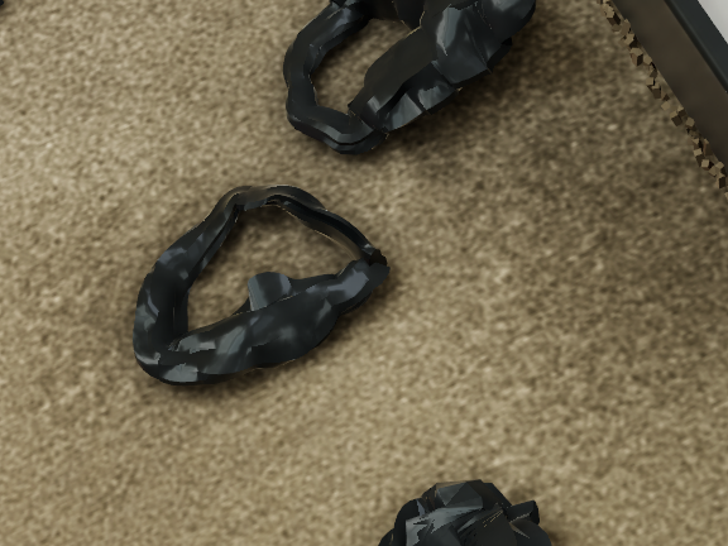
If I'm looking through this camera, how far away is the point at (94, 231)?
29.0 in
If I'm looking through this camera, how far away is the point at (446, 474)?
26.6 in
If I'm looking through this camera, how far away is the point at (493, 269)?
27.8 in
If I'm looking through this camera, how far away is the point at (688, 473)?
26.1 in
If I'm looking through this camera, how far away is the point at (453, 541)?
25.3 in
